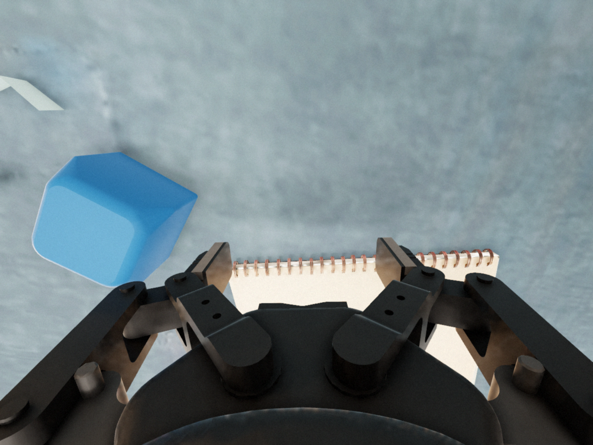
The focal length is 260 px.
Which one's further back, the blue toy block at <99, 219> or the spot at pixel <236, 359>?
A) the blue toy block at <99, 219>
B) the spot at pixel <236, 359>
A)
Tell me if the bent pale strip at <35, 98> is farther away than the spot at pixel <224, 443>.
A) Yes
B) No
A)
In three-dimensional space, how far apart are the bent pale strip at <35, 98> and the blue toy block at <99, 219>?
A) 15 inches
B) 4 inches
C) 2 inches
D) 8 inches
B)
